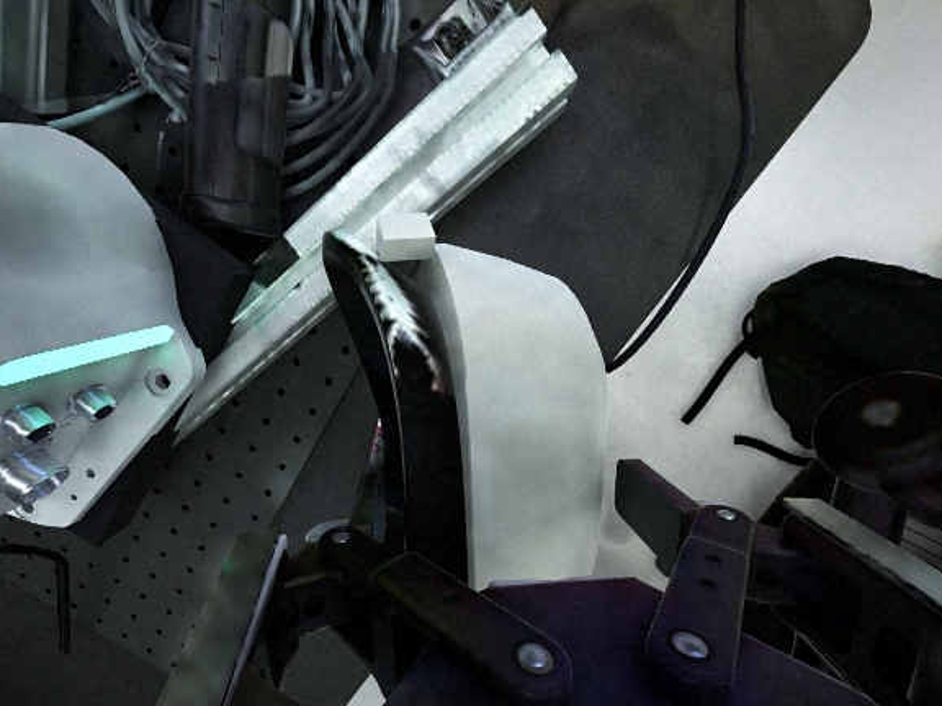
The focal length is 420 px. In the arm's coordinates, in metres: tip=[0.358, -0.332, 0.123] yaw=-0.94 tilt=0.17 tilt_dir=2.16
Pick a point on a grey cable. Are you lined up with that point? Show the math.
Grey cable: pixel (327, 103)
Spot straight below the gripper: (490, 423)
Error right in the image ≈ -0.085 m
Error up in the image ≈ 0.169 m
Image right, in the arm's axes = (cos(yaw), sin(yaw)) = (cos(-0.94), sin(-0.94)) = (0.590, -0.808)
Image up, in the arm's axes = (-sin(yaw), cos(yaw)) = (0.808, 0.590)
Move = error right × image right + error up × image up = -0.085 × (0.590, -0.808) + 0.169 × (0.808, 0.590) = (0.086, 0.168) m
New position = tip + move = (0.358, -0.332) + (0.086, 0.168) = (0.444, -0.164) m
Length of the move = √(0.086² + 0.168²) = 0.189 m
Lined up (within 0.02 m)? 0.189 ≥ 0.02, so no
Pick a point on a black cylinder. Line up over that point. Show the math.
Black cylinder: pixel (221, 87)
Spot straight below the gripper: (490, 423)
Error right in the image ≈ -0.131 m
Error up in the image ≈ 0.172 m
Image right, in the arm's axes = (cos(yaw), sin(yaw)) = (cos(-0.94), sin(-0.94)) = (0.590, -0.808)
Image up, in the arm's axes = (-sin(yaw), cos(yaw)) = (0.808, 0.590)
Move = error right × image right + error up × image up = -0.131 × (0.590, -0.808) + 0.172 × (0.808, 0.590) = (0.062, 0.207) m
New position = tip + move = (0.358, -0.332) + (0.062, 0.207) = (0.420, -0.125) m
Length of the move = √(0.062² + 0.207²) = 0.216 m
Lined up already (within 0.02 m)? 0.216 ≥ 0.02, so no
